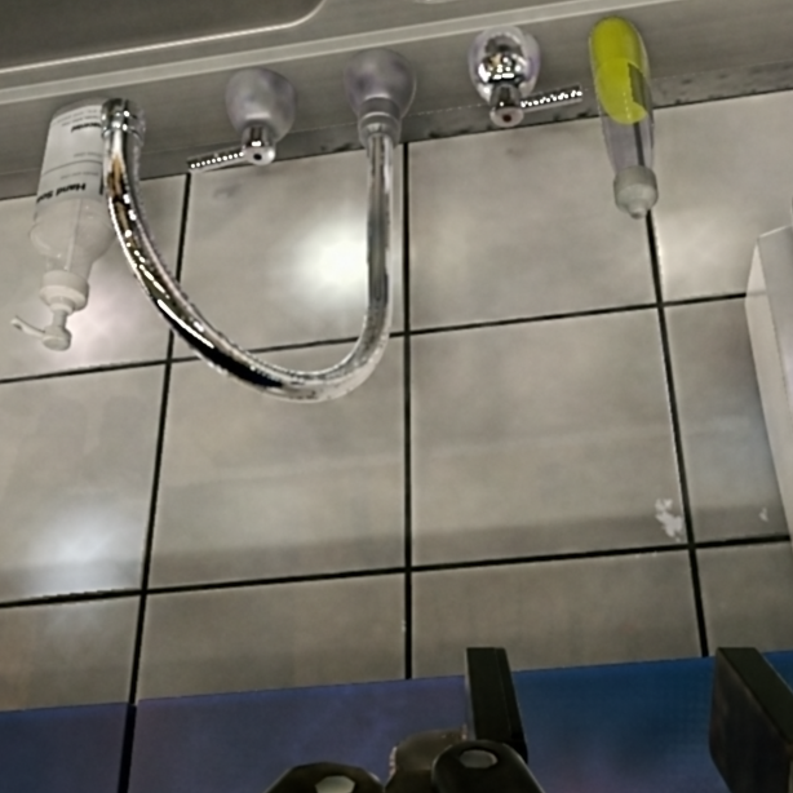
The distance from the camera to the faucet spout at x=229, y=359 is 22.1 in.
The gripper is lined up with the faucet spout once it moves 5.9 in to the left and 0.8 in up.
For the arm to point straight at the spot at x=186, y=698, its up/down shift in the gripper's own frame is 2.0 in down.
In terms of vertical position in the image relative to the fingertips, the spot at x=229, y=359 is further up.
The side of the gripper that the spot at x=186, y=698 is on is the left.
